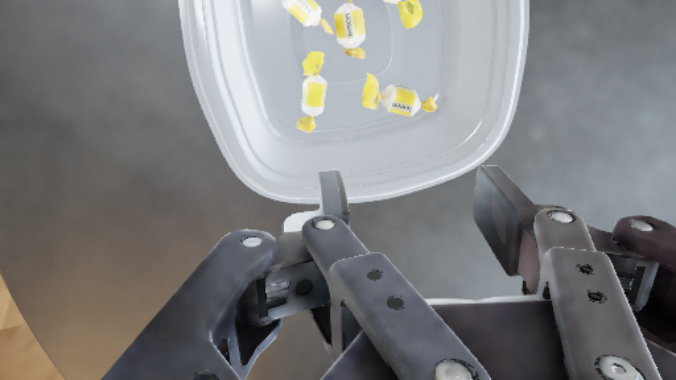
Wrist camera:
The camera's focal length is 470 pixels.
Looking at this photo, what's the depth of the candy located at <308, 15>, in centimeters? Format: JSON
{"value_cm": 26.6}
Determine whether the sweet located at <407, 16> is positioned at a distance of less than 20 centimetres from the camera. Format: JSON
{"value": false}
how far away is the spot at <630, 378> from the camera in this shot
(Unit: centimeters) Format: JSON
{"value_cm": 6.9}
